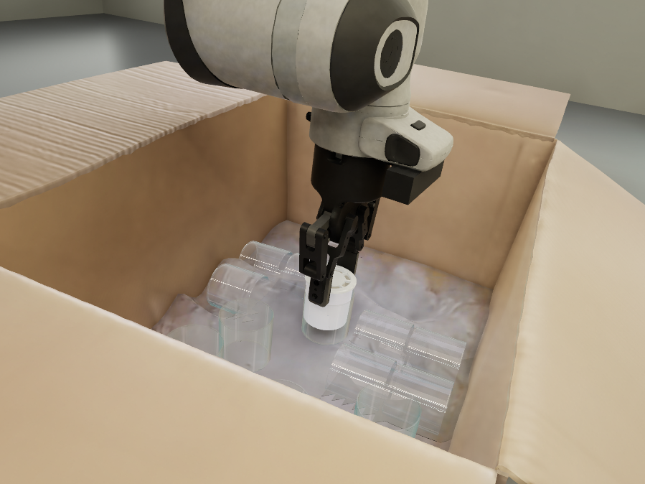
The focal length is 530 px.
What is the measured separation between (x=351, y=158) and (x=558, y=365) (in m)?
0.259

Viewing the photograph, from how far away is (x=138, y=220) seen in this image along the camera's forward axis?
49.6 centimetres

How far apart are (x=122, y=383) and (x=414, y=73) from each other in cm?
64.2

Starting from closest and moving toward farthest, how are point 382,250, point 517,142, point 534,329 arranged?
point 534,329, point 517,142, point 382,250

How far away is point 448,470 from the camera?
0.694 ft

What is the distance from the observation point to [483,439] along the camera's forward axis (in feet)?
1.000

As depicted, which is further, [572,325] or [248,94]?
[248,94]

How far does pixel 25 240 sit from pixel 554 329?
364 millimetres

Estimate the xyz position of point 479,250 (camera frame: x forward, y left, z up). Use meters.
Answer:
(0.690, -0.205, -0.012)

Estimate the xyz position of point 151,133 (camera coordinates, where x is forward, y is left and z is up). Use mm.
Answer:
(495, 159, 100)

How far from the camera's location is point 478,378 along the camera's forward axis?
44.8 cm

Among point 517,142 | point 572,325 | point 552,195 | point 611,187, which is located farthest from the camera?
point 517,142

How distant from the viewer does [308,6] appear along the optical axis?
342mm

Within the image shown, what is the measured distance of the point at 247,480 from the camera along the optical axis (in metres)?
0.204

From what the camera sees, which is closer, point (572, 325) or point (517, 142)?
point (572, 325)

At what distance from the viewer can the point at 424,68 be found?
30.62 inches

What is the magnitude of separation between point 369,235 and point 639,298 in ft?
0.911

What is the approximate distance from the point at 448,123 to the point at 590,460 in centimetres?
47.8

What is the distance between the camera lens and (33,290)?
0.924ft

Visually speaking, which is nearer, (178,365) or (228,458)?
(228,458)

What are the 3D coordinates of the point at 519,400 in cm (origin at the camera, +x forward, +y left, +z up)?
(24.6, -9.2, -7.4)

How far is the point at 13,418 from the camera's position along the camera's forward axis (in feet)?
0.715

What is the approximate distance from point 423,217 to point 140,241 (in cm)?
37.3
